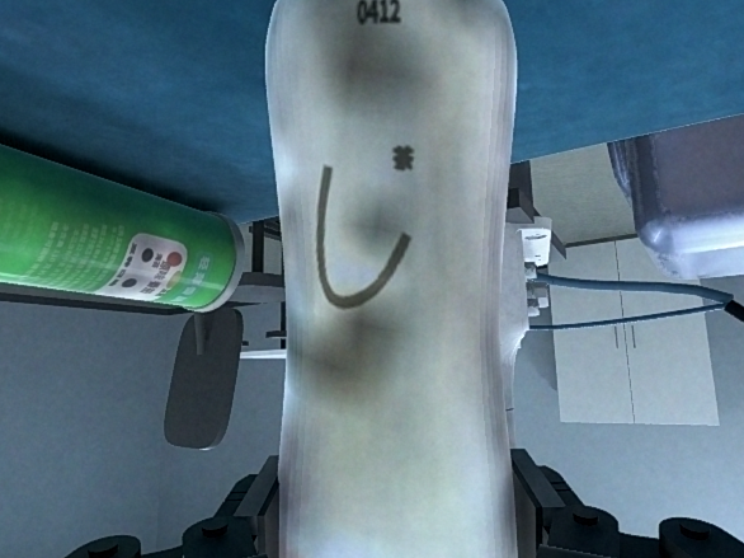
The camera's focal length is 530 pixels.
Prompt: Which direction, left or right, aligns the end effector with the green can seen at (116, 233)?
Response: left

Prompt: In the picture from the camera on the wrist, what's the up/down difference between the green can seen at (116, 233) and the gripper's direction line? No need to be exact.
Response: up 8 cm

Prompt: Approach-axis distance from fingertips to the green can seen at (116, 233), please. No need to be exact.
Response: 14 cm

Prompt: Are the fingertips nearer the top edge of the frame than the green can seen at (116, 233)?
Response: no

